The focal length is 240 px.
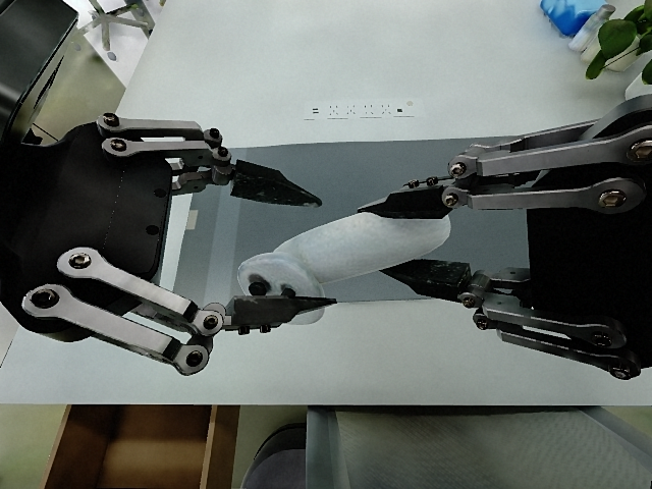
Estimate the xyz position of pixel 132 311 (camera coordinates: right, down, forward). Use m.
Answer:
(-0.083, 0.029, 0.104)

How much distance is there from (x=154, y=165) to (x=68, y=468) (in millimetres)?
626

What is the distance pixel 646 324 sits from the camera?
0.080m

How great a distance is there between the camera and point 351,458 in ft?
0.954

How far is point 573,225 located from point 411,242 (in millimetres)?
67

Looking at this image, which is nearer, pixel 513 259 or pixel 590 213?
pixel 590 213

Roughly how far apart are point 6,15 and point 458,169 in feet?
0.411

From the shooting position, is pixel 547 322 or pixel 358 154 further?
pixel 358 154

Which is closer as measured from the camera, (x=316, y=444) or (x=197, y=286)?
(x=316, y=444)

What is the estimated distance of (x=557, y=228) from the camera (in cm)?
8.4

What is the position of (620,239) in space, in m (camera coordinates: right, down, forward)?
(0.092, -0.001, 0.075)

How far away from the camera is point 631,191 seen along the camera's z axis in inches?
2.52

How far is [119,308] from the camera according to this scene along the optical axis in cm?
9.1

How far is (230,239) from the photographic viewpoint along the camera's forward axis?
45.1 cm

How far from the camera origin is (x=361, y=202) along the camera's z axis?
0.473 metres

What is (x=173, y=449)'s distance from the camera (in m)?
0.474

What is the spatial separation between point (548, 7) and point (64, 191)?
1135 millimetres
